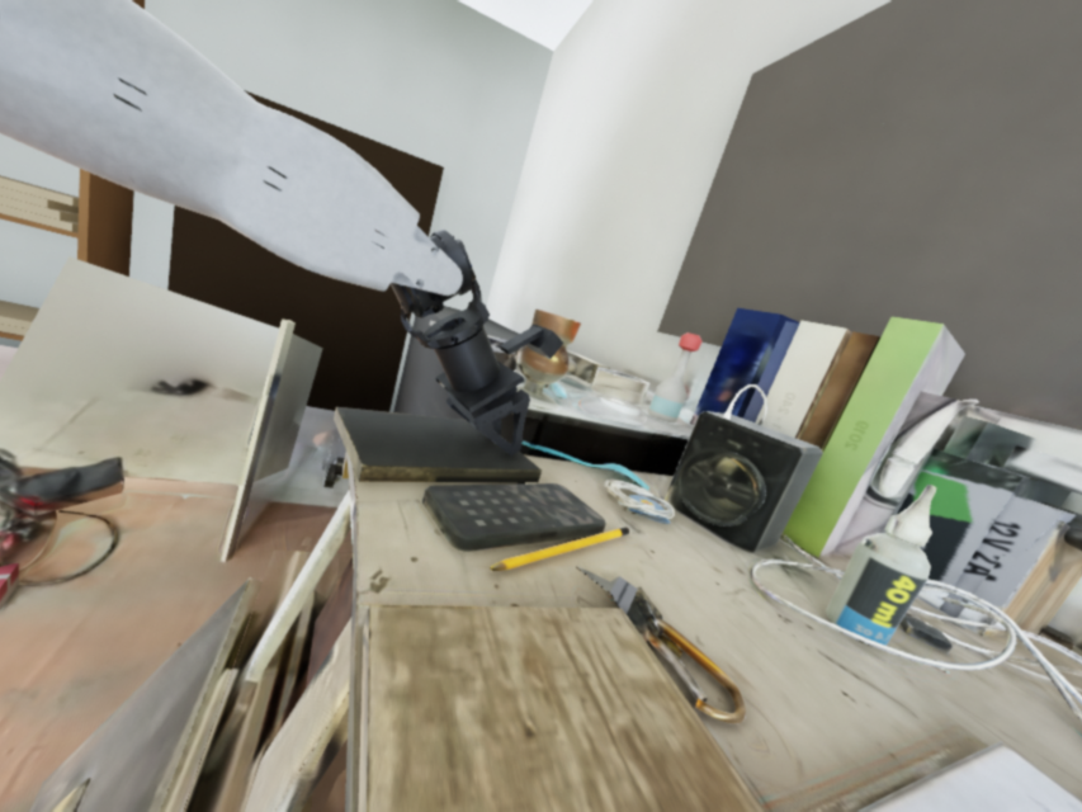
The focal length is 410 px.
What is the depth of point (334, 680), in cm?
34.8
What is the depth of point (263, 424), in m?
1.228
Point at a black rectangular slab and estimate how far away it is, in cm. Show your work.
Location: (419, 452)
Opposite edges: (343, 443), (532, 462)
Apparent span = √((532 - 343)² + (462 - 443)²) = 190 px
True span ≈ 20.8 cm
Distance = focal length × true span / apparent span = 410 × 20.8 / 190 = 44.9 cm
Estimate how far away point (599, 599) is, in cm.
29.9
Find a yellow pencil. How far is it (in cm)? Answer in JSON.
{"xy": [543, 552], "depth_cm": 32.4}
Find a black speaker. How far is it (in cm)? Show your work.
Location: (733, 470)
Opposite edges: (712, 531), (764, 426)
Apparent span = √((764 - 712)² + (531 - 426)²) = 117 px
True span ≈ 13.9 cm
Distance = focal length × true span / apparent span = 410 × 13.9 / 117 = 48.7 cm
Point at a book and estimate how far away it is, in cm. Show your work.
Location: (926, 352)
Opposite edges: (817, 556), (934, 322)
Apparent span = √((934 - 817)² + (556 - 322)²) = 262 px
True span ≈ 28.4 cm
Distance = focal length × true span / apparent span = 410 × 28.4 / 262 = 44.4 cm
